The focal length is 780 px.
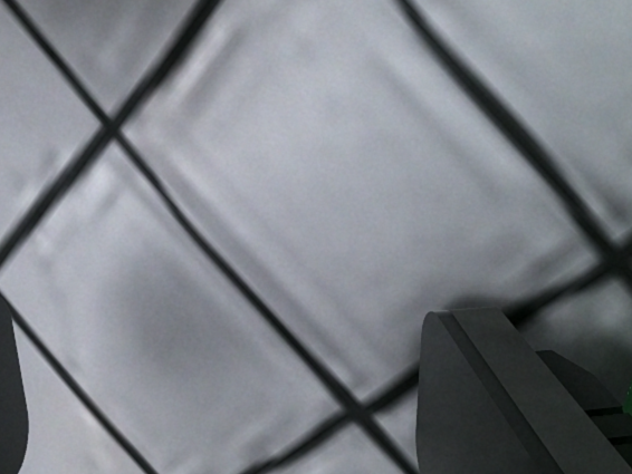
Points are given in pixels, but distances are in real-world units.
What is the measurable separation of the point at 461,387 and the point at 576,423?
0.01m

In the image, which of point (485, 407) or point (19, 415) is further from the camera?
point (19, 415)

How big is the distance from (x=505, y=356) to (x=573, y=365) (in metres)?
0.01

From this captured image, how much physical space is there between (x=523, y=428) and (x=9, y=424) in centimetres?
5.7

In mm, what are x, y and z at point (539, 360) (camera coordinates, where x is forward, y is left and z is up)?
(70, -20, -11)

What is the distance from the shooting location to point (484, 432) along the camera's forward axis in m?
0.07

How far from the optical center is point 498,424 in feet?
0.21

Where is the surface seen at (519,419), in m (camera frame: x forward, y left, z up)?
(0.061, -0.016, -0.014)

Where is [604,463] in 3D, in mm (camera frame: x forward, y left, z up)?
(57, -21, -16)

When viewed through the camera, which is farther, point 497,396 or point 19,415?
point 19,415

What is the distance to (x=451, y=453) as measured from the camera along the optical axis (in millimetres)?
76

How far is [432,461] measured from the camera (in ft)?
0.27

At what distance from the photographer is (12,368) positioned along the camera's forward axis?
0.287 ft

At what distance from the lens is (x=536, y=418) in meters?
0.06

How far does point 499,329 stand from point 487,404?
11mm

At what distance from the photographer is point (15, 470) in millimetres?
88

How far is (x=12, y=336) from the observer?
8.7cm

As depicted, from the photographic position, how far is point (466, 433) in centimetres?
7.1
